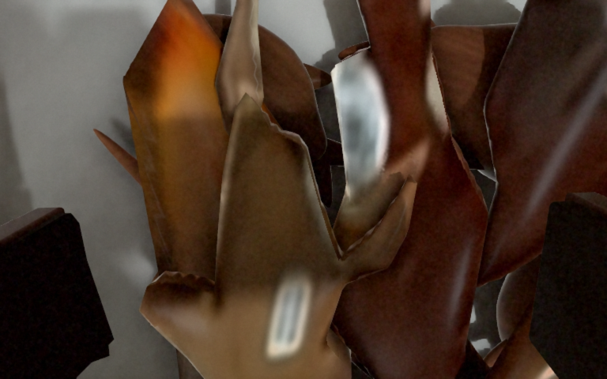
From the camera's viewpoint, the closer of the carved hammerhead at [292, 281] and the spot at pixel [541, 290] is the spot at pixel [541, 290].
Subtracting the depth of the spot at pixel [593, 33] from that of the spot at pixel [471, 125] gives 1.0 inches.
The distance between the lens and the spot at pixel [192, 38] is 4.8 inches.
